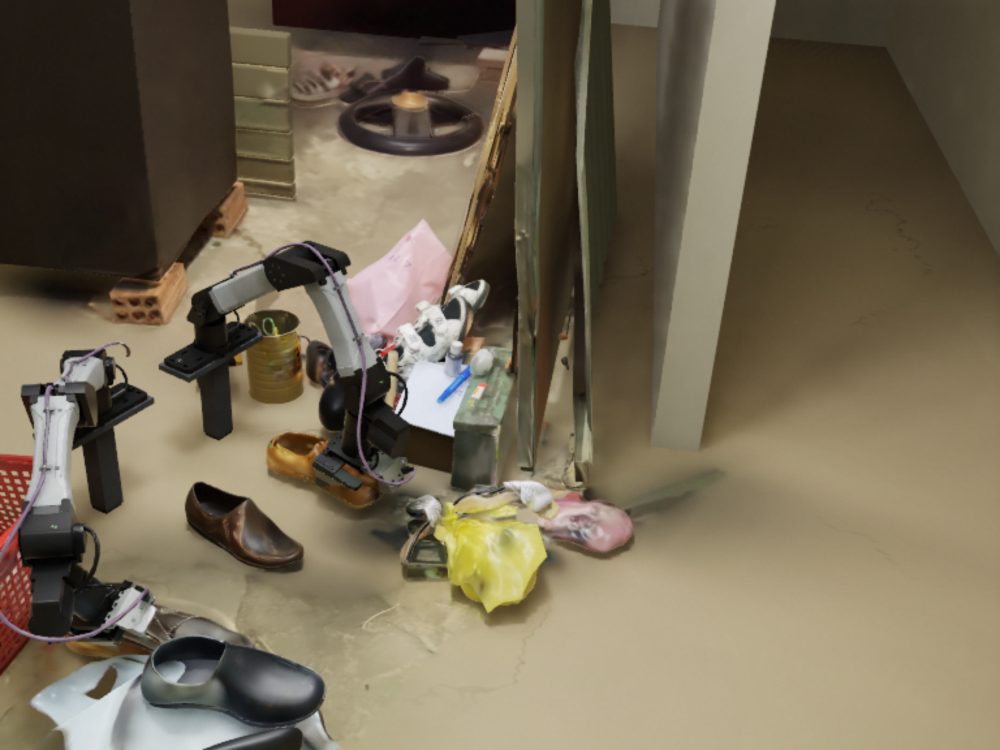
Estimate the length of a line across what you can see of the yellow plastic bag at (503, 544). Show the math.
Actual size ≈ 17.4 cm
Opposite edges: (448, 563), (540, 532)
Apparent size = √((540 - 448)² + (563 - 532)²) = 97 px
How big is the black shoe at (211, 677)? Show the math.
Actual size ≈ 24.5 cm
Opposite edges: (145, 664), (323, 700)
Apparent size = √((323 - 145)² + (700 - 664)²) = 182 px
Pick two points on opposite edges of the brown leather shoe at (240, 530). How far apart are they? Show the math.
Actual size ≈ 9.9 cm
Opposite edges: (227, 551), (257, 505)
Apparent size = √((257 - 227)² + (551 - 505)²) = 55 px
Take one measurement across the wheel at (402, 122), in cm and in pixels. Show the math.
Actual size ≈ 47.5 cm
Opposite edges: (338, 122), (484, 122)
Apparent size = 484 - 338 = 146 px
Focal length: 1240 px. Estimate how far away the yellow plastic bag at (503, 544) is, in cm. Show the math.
Distance = focal length · actual size / apparent size = 1240 · 17.4 / 97 = 222.4 cm
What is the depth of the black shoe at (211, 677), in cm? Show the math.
Distance = focal length · actual size / apparent size = 1240 · 24.5 / 182 = 166.9 cm
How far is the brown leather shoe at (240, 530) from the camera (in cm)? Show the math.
Distance = focal length · actual size / apparent size = 1240 · 9.9 / 55 = 223.2 cm
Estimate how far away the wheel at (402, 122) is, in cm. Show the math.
Distance = focal length · actual size / apparent size = 1240 · 47.5 / 146 = 403.4 cm
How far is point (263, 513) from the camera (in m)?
2.234
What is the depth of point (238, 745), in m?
1.634
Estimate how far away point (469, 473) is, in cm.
239.8
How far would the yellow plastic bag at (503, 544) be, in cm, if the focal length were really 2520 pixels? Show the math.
Distance = focal length · actual size / apparent size = 2520 · 17.4 / 97 = 452.0 cm
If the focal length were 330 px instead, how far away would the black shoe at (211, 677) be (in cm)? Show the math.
Distance = focal length · actual size / apparent size = 330 · 24.5 / 182 = 44.4 cm
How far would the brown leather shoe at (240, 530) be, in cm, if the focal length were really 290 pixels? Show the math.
Distance = focal length · actual size / apparent size = 290 · 9.9 / 55 = 52.2 cm
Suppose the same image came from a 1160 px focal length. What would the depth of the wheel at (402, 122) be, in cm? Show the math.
Distance = focal length · actual size / apparent size = 1160 · 47.5 / 146 = 377.4 cm
